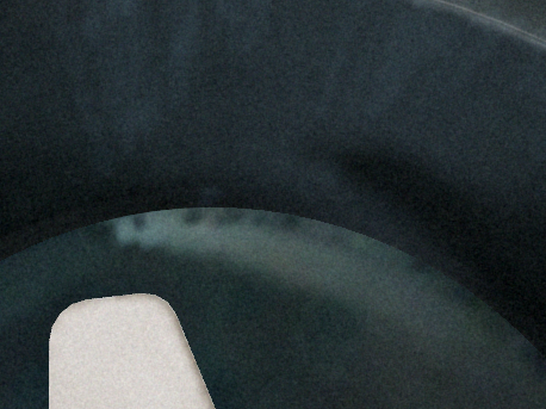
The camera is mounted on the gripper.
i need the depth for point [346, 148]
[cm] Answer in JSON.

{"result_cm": 14.2}

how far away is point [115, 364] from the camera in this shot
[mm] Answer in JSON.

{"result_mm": 104}

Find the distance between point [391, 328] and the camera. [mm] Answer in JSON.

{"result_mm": 162}

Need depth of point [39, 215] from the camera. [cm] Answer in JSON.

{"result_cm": 15.7}

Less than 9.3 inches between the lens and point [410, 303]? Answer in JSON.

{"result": true}

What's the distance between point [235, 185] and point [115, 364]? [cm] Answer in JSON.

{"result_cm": 6.3}

